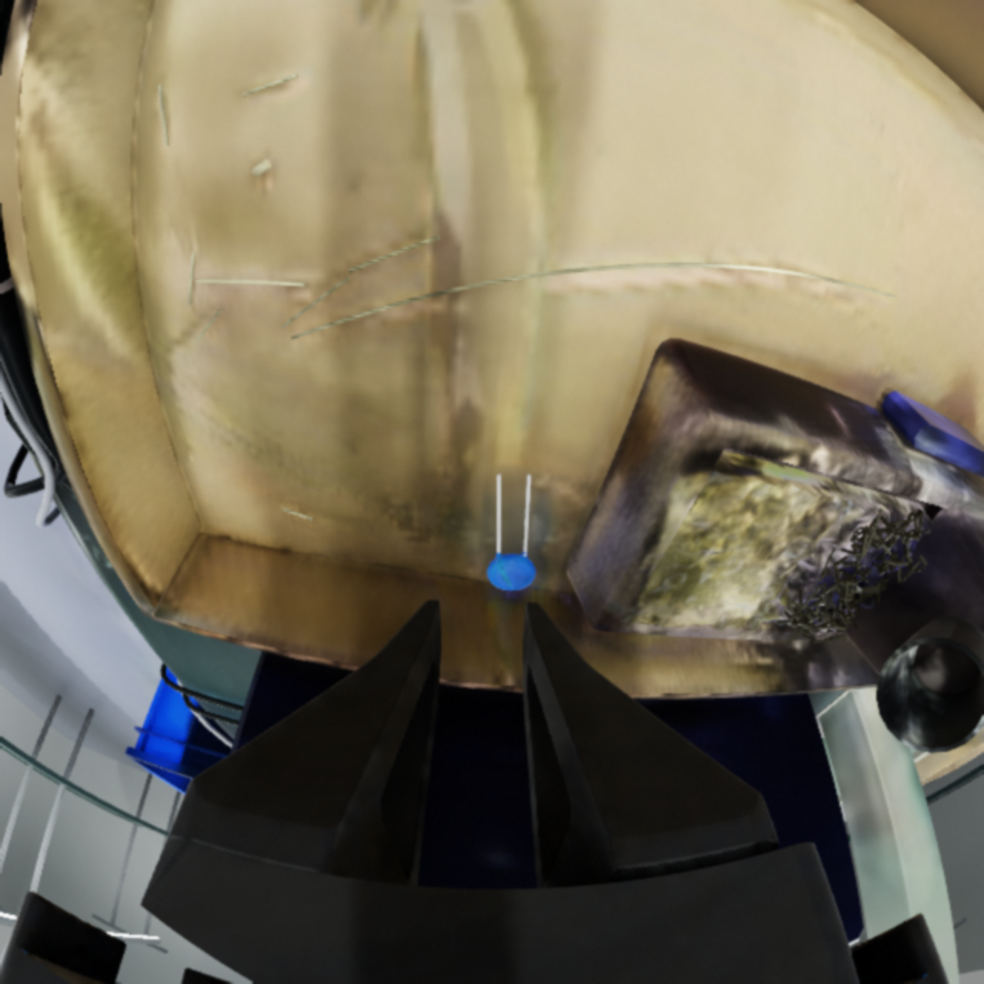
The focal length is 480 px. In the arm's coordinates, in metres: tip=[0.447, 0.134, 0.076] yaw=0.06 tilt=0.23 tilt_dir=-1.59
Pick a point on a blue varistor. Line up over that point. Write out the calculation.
Blue varistor: pixel (506, 568)
Spot straight below the gripper: (485, 551)
Offset right in the picture ≈ 0.006 m
Offset up in the picture ≈ -0.002 m
Picture right, in the arm's axes = (cos(yaw), sin(yaw)) = (cos(0.06), sin(0.06)) = (0.998, 0.060)
Picture up, in the arm's axes = (-sin(yaw), cos(yaw)) = (-0.060, 0.998)
Move = offset right × picture right + offset up × picture up = 0.006 × (0.998, 0.060) + (-0.002) × (-0.060, 0.998) = (0.006, -0.002) m
New position = tip + move = (0.447, 0.134) + (0.006, -0.002) = (0.453, 0.132) m
Distance to move = √(0.006² + (-0.002)²) = 0.006 m
Lined up to begin with (within 0.02 m)? 0.006 < 0.02, so yes
